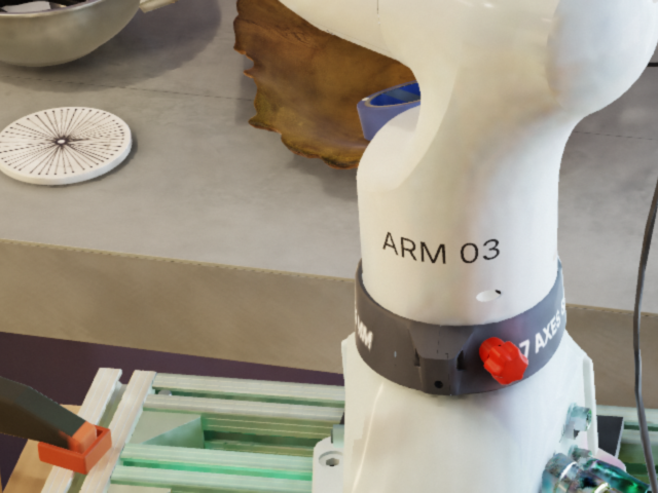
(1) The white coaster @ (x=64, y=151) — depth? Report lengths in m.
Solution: 2.28 meters.
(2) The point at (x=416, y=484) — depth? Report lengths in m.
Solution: 1.70 meters.
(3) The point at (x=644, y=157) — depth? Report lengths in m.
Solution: 2.23 meters.
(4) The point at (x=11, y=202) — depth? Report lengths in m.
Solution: 2.24 meters.
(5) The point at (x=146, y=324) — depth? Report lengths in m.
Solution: 2.20 meters.
